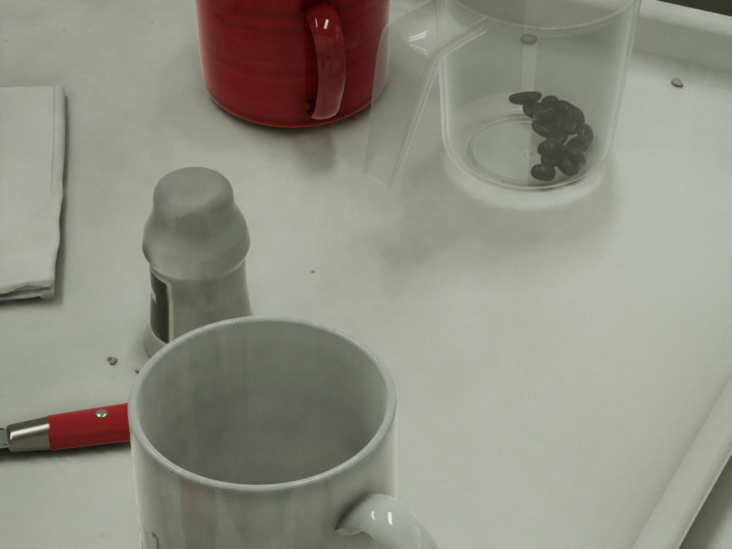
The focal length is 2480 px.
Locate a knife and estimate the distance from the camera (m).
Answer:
(100, 430), 0.870 m

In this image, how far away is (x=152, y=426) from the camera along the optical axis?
0.77 meters

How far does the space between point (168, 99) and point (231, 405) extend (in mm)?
281

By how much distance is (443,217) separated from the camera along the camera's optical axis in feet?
3.22

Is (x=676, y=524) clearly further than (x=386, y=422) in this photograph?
Yes

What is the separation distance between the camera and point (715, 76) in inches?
41.43

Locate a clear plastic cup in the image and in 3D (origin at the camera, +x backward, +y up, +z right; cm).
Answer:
[521,99], at (-95.2, 6.7, 6.0)

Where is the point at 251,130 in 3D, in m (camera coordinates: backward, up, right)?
(-1.030, 0.060, -0.048)

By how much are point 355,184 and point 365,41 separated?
6.2 centimetres

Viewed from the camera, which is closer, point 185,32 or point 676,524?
point 676,524

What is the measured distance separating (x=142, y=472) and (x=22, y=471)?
13.7 centimetres

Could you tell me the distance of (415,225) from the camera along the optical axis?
977 millimetres

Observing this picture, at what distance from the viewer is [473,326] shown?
927mm

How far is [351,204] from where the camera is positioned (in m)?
0.99

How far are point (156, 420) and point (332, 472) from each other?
7.7cm

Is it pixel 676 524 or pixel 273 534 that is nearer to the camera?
pixel 273 534

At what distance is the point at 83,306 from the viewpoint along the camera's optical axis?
0.94 metres

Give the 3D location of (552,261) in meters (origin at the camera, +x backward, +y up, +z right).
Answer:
(-0.958, 0.005, 0.072)

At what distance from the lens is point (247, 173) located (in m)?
1.01
